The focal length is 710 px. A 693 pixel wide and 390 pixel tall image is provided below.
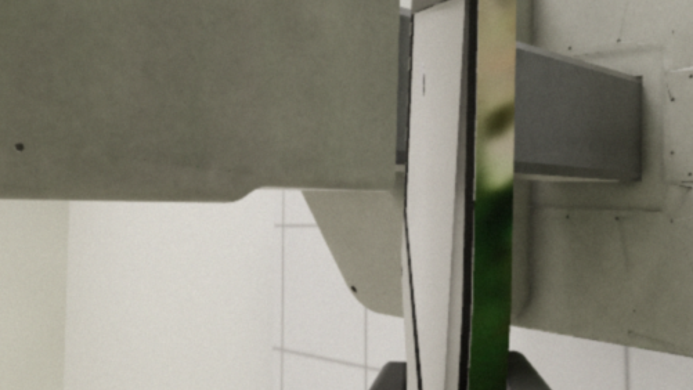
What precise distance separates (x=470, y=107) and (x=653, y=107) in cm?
76.5

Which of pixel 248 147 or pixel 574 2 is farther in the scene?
pixel 574 2

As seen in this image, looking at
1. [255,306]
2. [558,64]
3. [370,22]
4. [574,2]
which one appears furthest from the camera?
[255,306]

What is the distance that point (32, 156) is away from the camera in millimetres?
348

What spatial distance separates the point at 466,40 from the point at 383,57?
1.335ft

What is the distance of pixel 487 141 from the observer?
3.61 inches

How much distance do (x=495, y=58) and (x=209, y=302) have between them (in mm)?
1945

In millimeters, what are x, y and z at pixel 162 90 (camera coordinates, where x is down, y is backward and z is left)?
(-56, -389, 98)

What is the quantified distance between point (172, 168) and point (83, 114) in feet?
0.176

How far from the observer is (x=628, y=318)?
79.4 centimetres

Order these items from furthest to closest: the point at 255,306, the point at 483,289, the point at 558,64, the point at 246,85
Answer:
1. the point at 255,306
2. the point at 558,64
3. the point at 246,85
4. the point at 483,289

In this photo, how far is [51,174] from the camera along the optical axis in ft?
1.160

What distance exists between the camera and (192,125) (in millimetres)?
401

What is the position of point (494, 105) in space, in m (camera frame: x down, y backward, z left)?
(-0.012, -0.092, -0.019)

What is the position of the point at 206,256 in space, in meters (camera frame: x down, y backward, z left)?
(0.167, -1.992, 0.379)

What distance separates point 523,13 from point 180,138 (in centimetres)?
61.5

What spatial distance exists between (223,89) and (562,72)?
1.278 feet

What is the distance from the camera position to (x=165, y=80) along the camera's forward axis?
390 millimetres

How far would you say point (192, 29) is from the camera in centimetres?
40.0

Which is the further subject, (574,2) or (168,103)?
(574,2)

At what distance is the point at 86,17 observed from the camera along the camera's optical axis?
36.2cm

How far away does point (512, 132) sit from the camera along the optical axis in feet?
0.301

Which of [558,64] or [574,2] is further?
[574,2]
